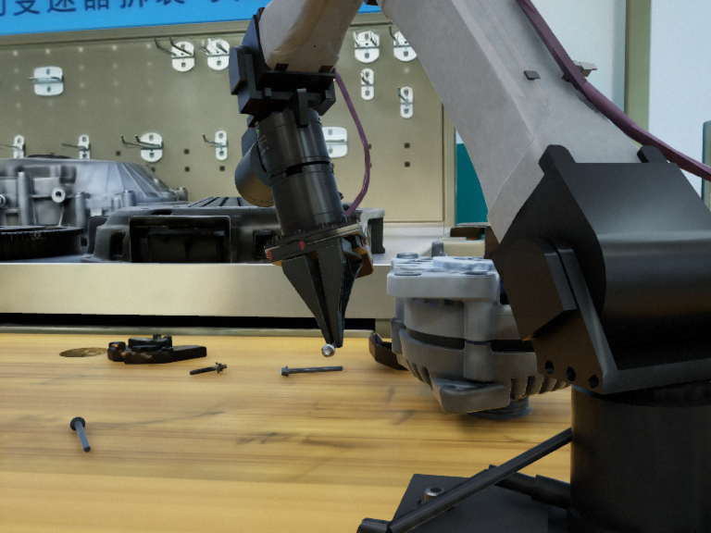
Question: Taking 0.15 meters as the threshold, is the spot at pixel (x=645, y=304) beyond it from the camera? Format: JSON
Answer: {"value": true}

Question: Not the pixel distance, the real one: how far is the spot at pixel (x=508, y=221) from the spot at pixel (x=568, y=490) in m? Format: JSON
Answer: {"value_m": 0.118}

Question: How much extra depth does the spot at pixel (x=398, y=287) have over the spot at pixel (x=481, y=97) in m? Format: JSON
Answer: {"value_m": 0.146}

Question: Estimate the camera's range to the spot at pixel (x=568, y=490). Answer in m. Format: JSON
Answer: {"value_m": 0.339}

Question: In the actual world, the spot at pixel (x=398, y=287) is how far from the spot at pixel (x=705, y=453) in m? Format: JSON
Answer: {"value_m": 0.257}

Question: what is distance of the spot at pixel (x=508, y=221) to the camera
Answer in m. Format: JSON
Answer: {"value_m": 0.354}

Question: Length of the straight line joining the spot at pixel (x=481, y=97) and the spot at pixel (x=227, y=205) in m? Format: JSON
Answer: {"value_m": 0.756}

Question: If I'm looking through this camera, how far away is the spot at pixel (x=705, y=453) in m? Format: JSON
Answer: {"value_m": 0.299}

